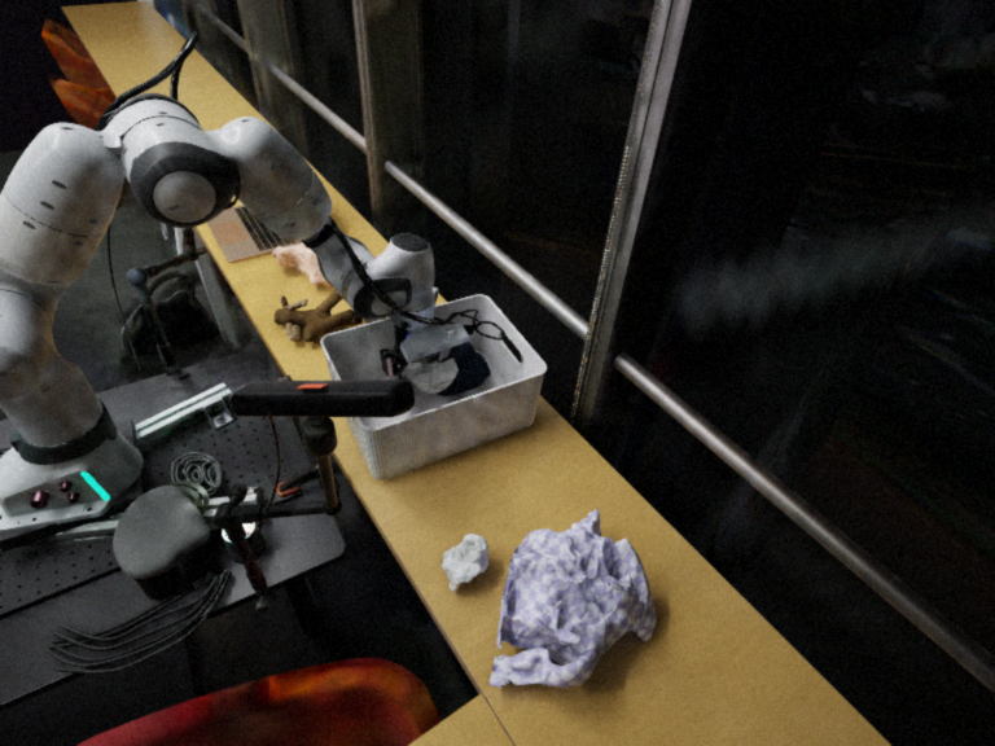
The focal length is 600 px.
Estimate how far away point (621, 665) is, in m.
0.936
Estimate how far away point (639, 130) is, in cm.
90.2
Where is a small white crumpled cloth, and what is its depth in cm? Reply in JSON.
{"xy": [464, 569], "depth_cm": 97.8}
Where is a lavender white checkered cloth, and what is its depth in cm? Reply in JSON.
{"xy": [588, 576], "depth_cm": 91.5}
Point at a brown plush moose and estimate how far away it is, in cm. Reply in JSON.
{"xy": [311, 319], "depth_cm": 143.7}
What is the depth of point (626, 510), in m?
1.146
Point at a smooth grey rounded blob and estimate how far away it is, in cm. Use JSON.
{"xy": [148, 561], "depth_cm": 90.2}
